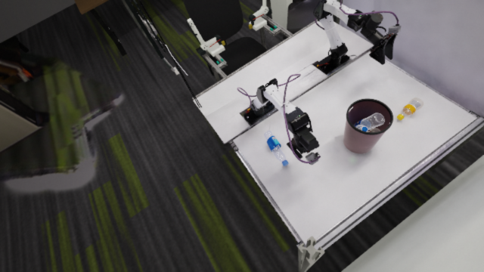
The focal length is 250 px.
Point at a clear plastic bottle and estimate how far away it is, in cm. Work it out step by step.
Location: (276, 150)
Endpoints: (267, 130), (283, 163)
Span in the image = sqrt((283 - 267)^2 + (163 - 130)^2) = 37 px
Physical span: about 21.2 cm
Depth = focal length * physical span / span in the image = 250 * 21.2 / 37 = 143.2 cm
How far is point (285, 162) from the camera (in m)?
1.343
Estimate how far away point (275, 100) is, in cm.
106.3
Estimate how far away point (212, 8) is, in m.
2.080
